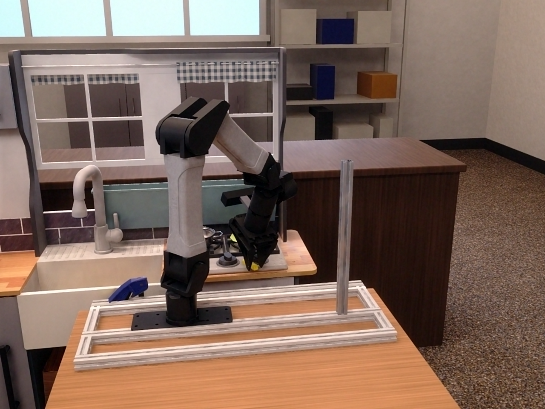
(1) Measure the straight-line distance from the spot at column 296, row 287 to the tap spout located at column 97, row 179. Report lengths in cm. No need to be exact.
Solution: I'd say 59 cm.
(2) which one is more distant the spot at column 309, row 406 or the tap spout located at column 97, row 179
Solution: The tap spout located at column 97, row 179.
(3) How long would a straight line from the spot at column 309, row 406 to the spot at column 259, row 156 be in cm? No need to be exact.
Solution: It comes to 52 cm.
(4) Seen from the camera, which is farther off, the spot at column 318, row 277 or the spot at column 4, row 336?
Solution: The spot at column 318, row 277 lies farther out.
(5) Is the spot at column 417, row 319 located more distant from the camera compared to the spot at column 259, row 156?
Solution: Yep
